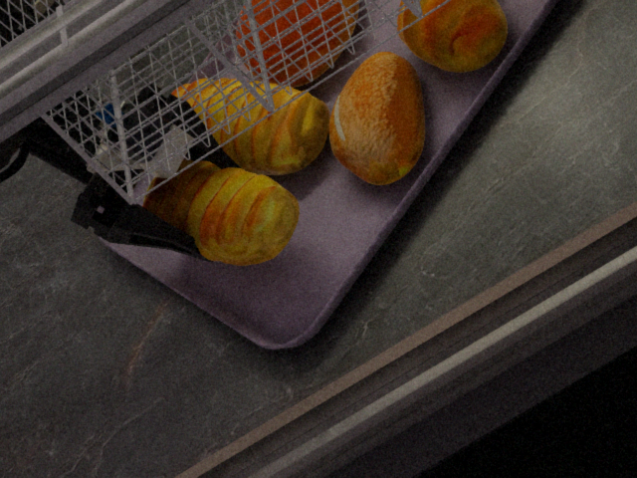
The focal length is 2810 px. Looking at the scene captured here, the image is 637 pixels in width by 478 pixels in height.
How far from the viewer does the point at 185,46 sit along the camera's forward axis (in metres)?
2.15

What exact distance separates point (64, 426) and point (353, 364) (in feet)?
0.84

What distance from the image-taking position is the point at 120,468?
1959 mm

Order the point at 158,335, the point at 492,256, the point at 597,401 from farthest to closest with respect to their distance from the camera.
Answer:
the point at 597,401
the point at 158,335
the point at 492,256

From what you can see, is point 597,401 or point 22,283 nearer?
point 22,283

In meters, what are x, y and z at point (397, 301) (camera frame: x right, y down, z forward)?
(0.053, 0.042, 1.882)

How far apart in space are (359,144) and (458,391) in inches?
7.49

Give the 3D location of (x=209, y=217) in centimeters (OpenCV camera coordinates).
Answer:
(-7.5, -1.5, 192.8)

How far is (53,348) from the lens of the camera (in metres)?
2.07

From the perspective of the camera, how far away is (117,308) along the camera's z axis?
6.712 feet

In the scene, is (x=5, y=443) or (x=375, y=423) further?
(x=5, y=443)

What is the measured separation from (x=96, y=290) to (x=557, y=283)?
399mm

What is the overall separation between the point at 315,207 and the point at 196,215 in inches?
3.47

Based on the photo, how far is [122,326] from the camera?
2033 millimetres

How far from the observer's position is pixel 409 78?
1.95m

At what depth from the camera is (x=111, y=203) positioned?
6.371ft

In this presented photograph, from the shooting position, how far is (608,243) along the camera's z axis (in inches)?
71.55
